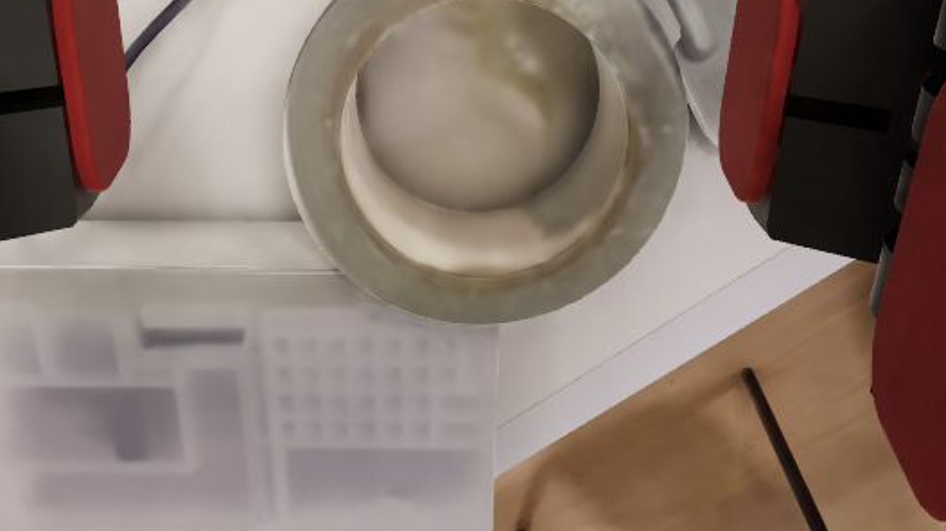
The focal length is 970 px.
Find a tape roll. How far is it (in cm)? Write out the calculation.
Pixel: (438, 273)
Opposite edges: (321, 13), (649, 240)
Apparent span = sqrt((649 - 321)**2 + (240 - 13)**2) = 399 px
True span ~ 10.4 cm
Depth = focal length * true span / apparent span = 970 * 10.4 / 399 = 25.3 cm
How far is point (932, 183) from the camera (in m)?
0.083
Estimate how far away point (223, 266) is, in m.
0.286
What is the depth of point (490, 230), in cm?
29.8
